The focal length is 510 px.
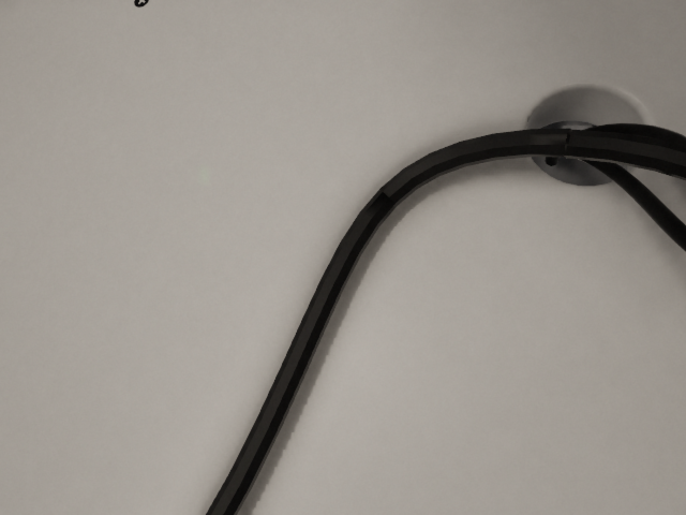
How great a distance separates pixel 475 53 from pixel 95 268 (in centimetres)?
10.9

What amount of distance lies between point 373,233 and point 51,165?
96 millimetres

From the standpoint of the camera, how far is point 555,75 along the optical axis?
0.392 feet

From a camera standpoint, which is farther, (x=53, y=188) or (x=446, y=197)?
(x=53, y=188)

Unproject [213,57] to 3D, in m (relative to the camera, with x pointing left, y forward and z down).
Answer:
(0.036, 0.142, -0.056)

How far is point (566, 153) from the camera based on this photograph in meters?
0.097

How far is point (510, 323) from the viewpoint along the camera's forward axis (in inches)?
4.11

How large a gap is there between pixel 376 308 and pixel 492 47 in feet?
0.230

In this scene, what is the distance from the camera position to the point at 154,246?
0.127 meters

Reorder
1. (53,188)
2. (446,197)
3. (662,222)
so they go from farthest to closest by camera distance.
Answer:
(53,188) > (446,197) > (662,222)

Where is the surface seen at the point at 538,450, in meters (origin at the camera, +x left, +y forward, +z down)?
(-0.037, 0.096, 0.036)

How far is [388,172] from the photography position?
0.395 feet

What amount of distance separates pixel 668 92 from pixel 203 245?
111 millimetres

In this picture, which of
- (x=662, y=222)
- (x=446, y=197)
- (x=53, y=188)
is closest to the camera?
(x=662, y=222)

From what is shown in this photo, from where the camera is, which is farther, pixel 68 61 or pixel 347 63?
pixel 68 61

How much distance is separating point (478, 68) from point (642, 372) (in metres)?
0.076

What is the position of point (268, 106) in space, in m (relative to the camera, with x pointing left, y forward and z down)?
(0.020, 0.133, -0.039)

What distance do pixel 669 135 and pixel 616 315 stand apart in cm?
3.5

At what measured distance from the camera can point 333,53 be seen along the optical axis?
134 millimetres

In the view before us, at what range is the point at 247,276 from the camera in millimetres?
119

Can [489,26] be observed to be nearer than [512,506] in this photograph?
No

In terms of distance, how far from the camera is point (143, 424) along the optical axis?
113 mm

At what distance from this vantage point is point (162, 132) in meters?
0.137
